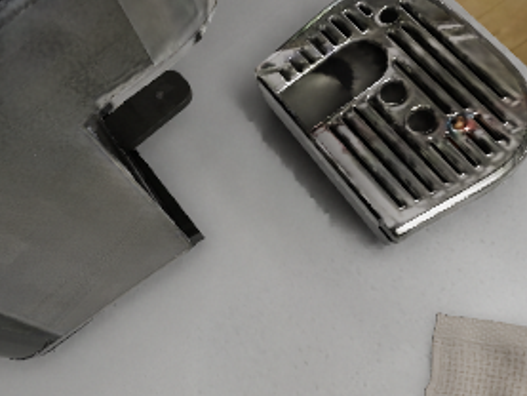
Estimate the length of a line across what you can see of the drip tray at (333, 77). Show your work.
Real span ≈ 14.5 cm
Opposite edges: (323, 170), (484, 37)
Span in pixels = √((484 - 323)² + (170 - 37)²) = 209 px
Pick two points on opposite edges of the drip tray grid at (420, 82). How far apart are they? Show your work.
Real span ≈ 12.9 cm
Opposite edges: (333, 157), (473, 38)
Span in pixels = √((473 - 333)² + (157 - 38)²) = 184 px
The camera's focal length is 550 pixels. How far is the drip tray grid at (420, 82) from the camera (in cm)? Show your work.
Distance = focal length · real span / span in pixels = 550 · 12.9 / 184 = 38.6 cm
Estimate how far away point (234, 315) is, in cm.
43.8
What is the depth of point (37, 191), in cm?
27.6
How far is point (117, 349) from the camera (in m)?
0.46
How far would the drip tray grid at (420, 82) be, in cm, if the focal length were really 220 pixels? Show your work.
Distance = focal length · real span / span in pixels = 220 · 12.9 / 184 = 15.4 cm
